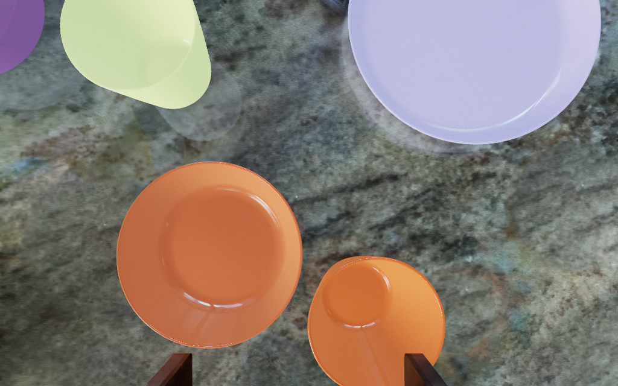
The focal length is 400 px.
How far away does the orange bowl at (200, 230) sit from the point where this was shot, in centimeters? ~30.4 cm.
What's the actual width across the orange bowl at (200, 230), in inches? ~4.7 in.
